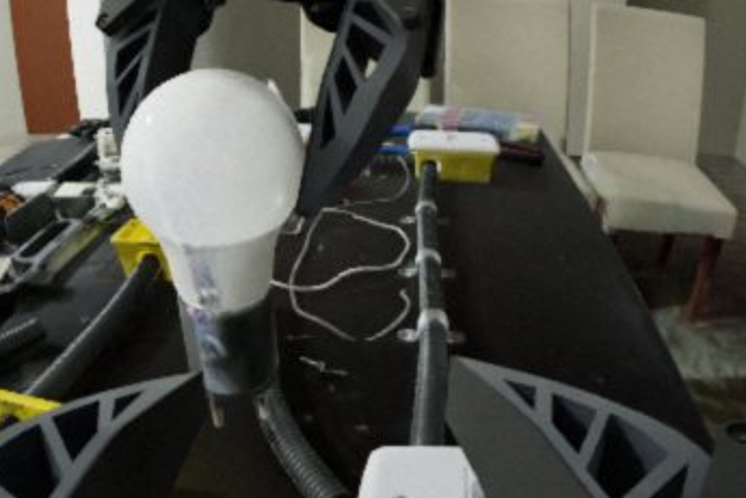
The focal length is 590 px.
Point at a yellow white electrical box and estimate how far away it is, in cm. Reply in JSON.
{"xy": [459, 150], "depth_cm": 72.3}
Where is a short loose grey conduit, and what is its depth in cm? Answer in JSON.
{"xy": [290, 453], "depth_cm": 31.6}
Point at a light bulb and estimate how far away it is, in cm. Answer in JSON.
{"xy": [178, 150], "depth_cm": 15.5}
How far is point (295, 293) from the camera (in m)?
0.509
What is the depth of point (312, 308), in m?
0.487
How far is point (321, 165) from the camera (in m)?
0.172
